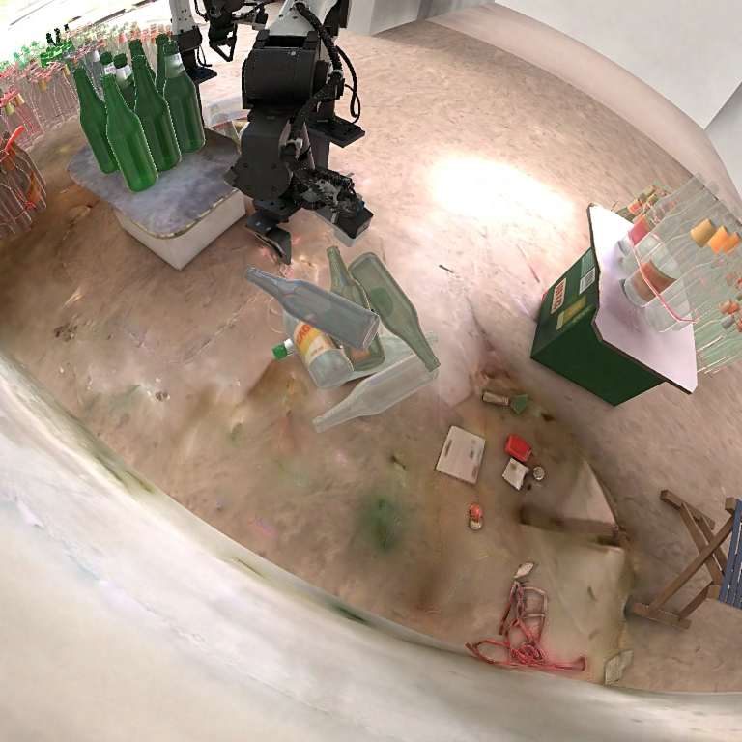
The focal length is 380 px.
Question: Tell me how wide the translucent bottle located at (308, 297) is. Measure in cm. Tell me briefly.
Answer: Maybe 7 centimetres.

